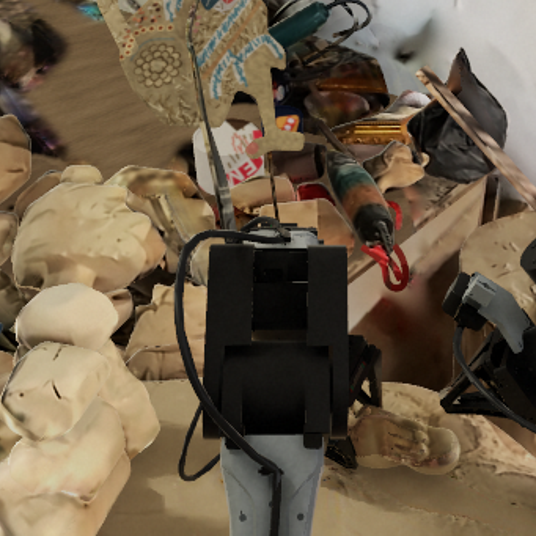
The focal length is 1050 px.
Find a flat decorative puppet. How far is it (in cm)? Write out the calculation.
Location: (206, 55)
Endpoints: (127, 78), (267, 14)
Size in the image = sqrt((267 - 127)**2 + (78 - 14)**2) = 154 px
Real size ~ 16.0 cm
Distance = focal length * real size / size in the image = 1050 * 16.0 / 154 = 109.1 cm
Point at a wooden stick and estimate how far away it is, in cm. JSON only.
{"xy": [447, 101], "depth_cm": 159.7}
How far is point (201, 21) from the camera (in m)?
1.090
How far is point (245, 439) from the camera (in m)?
0.632
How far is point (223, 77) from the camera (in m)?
1.101
